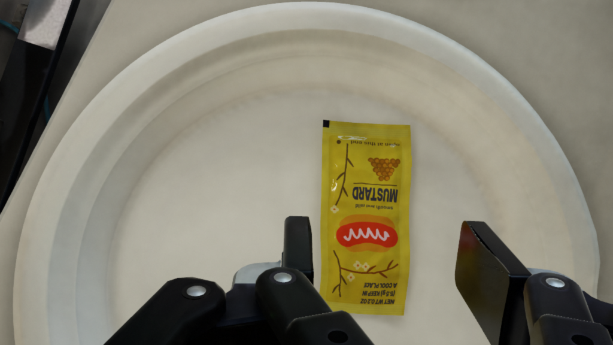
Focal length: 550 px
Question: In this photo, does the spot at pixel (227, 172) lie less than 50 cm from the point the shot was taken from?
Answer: yes

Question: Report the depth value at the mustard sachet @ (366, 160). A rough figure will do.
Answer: 23 cm

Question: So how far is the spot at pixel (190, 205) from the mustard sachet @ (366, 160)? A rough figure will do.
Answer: 8 cm

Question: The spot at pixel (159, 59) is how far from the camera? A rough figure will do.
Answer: 22 cm

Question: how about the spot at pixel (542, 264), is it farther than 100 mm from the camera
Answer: yes

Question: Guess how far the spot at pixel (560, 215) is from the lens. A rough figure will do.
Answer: 22 cm

